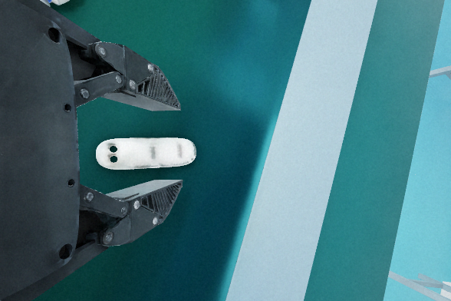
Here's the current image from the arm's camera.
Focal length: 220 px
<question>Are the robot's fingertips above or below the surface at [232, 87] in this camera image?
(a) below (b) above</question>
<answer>a</answer>
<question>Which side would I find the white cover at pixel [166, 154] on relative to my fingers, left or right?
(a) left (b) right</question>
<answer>a</answer>
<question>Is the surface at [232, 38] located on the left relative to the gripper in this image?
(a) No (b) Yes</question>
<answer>a</answer>
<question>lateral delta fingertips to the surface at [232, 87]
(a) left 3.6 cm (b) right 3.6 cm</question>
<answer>b</answer>
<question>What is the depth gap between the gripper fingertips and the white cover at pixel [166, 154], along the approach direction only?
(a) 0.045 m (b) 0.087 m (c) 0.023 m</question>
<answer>a</answer>
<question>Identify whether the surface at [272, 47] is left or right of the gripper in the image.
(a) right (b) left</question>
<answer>a</answer>
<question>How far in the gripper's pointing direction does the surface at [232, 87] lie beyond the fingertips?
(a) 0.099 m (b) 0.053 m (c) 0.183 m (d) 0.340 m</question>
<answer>a</answer>
